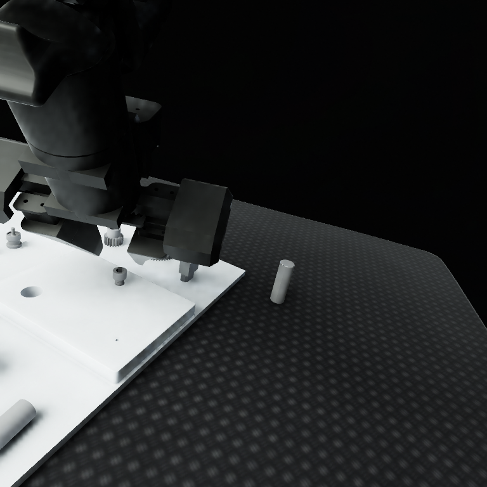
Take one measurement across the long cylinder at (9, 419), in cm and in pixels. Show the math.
Actual size ~ 1.4 cm
Opposite edges: (3, 413), (19, 430)
Size in pixels = sqrt((19 - 3)**2 + (430 - 413)**2) = 23 px
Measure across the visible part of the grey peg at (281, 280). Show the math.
Actual size ~ 5.1 cm
Opposite edges: (275, 303), (288, 260)
Size in pixels = sqrt((288 - 275)**2 + (303 - 260)**2) = 45 px
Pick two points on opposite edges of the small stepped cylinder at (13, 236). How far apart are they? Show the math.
Actual size ~ 2.4 cm
Opposite edges: (13, 227), (14, 249)
Size in pixels = sqrt((14 - 13)**2 + (249 - 227)**2) = 22 px
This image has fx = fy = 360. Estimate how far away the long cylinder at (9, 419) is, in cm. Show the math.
Distance from the camera = focal length * actual size / size in pixels = 360 * 1.4 / 23 = 21.9 cm
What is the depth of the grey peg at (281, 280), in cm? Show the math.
Distance from the camera = focal length * actual size / size in pixels = 360 * 5.1 / 45 = 40.8 cm
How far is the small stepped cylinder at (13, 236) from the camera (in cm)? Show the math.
Distance from the camera = focal length * actual size / size in pixels = 360 * 2.4 / 22 = 39.3 cm
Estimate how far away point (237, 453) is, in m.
0.24
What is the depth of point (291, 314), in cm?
39.0
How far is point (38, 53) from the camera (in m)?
0.14
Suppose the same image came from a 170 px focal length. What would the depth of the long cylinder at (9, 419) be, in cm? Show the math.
Distance from the camera = focal length * actual size / size in pixels = 170 * 1.4 / 23 = 10.3 cm
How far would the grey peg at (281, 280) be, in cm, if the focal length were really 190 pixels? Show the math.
Distance from the camera = focal length * actual size / size in pixels = 190 * 5.1 / 45 = 21.5 cm
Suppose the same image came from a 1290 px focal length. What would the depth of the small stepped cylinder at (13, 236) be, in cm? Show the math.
Distance from the camera = focal length * actual size / size in pixels = 1290 * 2.4 / 22 = 140.7 cm
